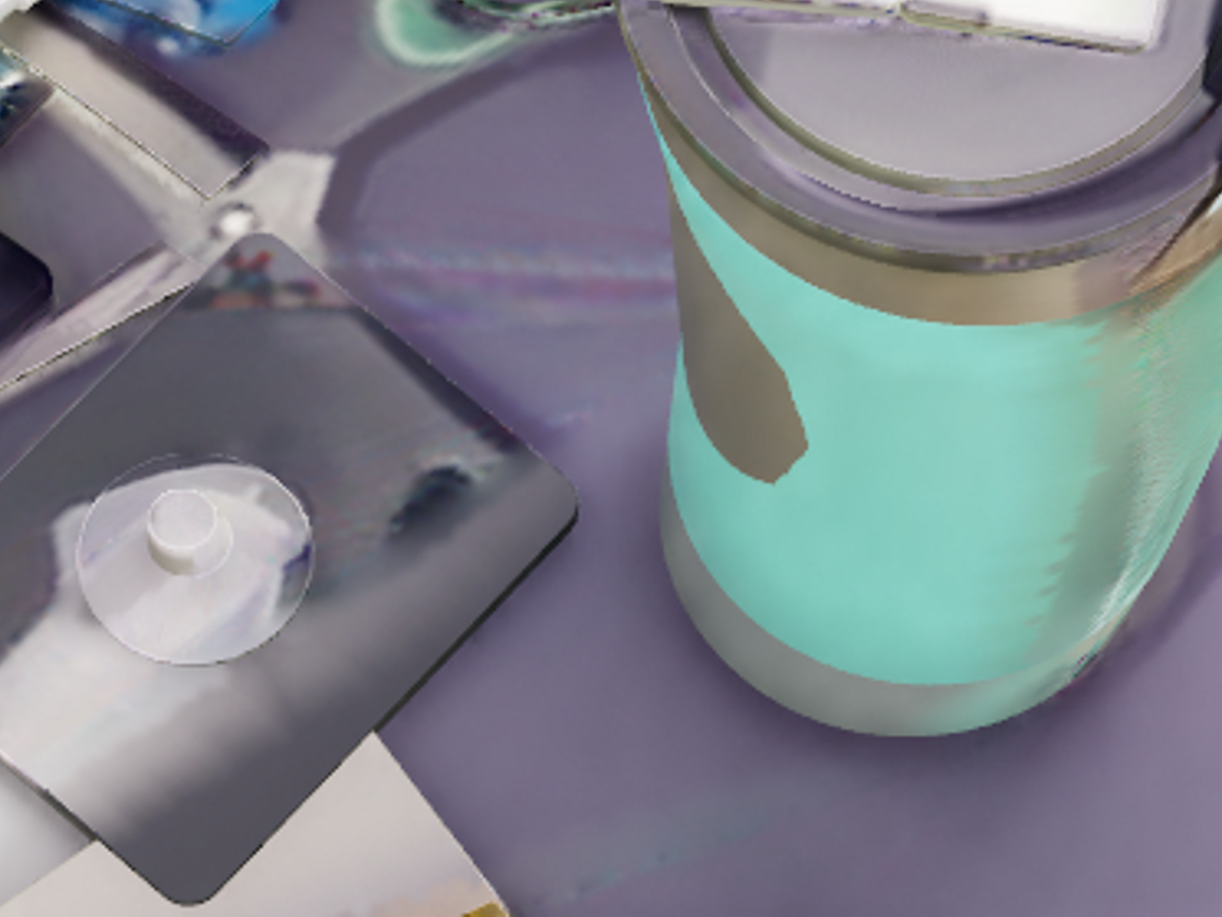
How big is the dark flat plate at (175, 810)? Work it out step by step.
Real size ≈ 8.5 cm
Edges: (17, 778), (429, 362)
Size in the image = sqrt((429 - 17)^2 + (778 - 362)^2) = 585 px
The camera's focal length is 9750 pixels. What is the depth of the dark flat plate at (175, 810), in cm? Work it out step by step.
Depth = focal length * real size / size in the image = 9750 * 8.5 / 585 = 141.7 cm
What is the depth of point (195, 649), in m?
1.370
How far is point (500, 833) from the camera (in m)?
1.363
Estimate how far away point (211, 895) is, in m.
1.355
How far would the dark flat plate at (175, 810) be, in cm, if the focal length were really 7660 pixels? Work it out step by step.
Depth = focal length * real size / size in the image = 7660 * 8.5 / 585 = 111.3 cm
